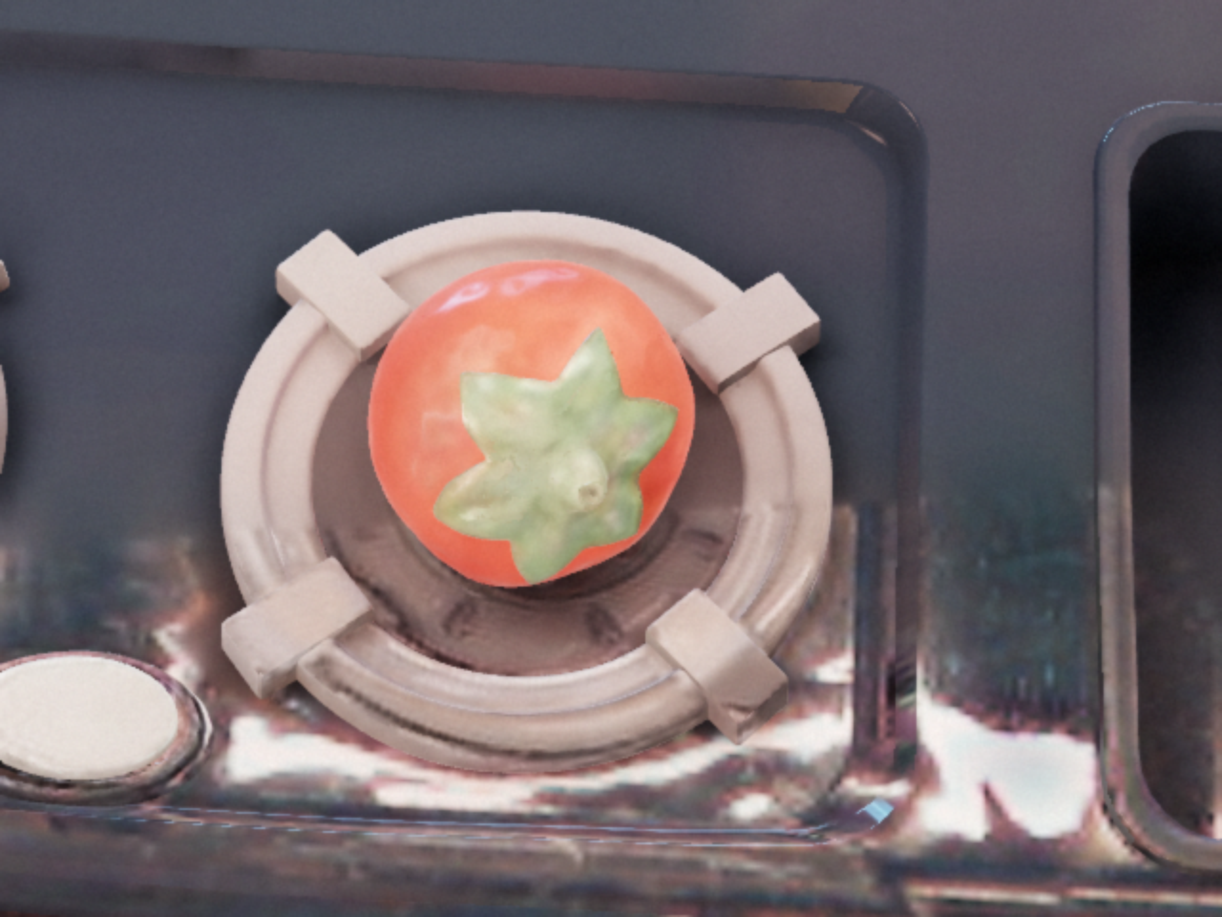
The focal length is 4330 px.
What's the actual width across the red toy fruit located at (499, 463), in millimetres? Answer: Roughly 41 mm.
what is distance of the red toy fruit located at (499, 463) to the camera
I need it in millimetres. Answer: Roughly 531 mm.
